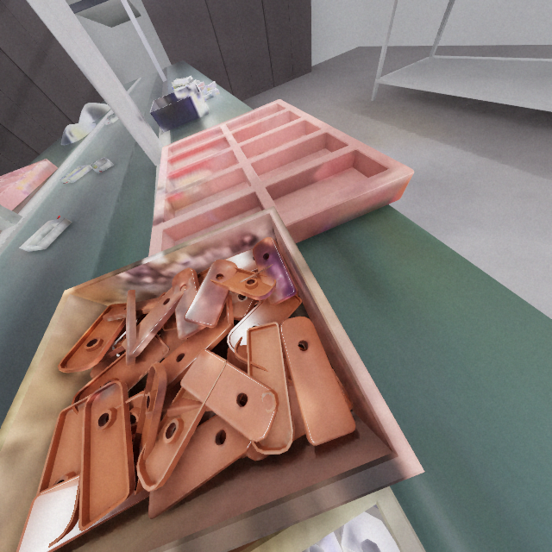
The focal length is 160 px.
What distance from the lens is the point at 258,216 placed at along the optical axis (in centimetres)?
13.8

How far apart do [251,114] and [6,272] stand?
0.639 m

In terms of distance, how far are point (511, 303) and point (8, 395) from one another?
20.52 inches

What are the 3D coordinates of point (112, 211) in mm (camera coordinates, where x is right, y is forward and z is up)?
(-382, 375, 150)

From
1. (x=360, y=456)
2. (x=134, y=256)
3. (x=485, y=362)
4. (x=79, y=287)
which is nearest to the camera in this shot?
(x=360, y=456)

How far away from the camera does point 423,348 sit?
0.126m

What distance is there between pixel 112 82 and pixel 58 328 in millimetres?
508

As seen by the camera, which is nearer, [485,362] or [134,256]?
[485,362]

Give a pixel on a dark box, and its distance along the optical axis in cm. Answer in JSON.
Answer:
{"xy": [187, 108], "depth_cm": 57.9}

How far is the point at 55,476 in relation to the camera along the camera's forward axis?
3.64 inches

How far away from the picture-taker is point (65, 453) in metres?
0.098

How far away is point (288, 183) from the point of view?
22.9cm

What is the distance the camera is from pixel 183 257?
0.146m

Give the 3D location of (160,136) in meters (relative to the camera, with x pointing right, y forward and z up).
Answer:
(-0.422, 0.588, 0.510)

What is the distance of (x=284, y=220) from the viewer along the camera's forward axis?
7.08 inches

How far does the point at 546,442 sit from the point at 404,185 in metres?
0.224

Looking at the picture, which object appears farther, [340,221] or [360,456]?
[340,221]

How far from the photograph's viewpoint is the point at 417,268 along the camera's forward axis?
15.8cm
